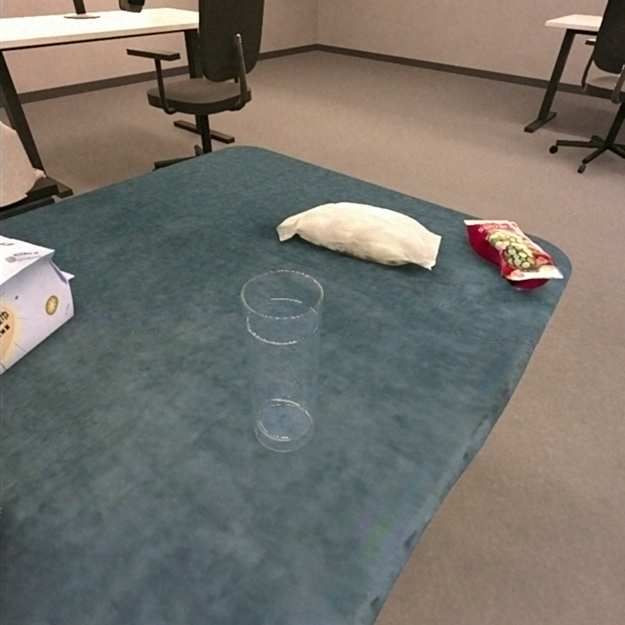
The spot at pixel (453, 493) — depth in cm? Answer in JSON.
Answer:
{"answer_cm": 113.9}
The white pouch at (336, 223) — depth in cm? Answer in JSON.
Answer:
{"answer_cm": 59.2}
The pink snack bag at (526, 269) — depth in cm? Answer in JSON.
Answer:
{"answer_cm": 51.9}
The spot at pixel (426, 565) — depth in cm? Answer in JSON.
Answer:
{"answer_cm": 100.2}
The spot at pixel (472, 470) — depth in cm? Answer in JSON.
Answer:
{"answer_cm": 119.1}
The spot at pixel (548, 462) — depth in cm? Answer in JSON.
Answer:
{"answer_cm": 121.7}
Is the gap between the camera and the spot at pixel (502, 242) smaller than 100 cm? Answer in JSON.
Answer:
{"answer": true}
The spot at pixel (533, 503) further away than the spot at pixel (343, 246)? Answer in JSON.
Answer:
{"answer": true}
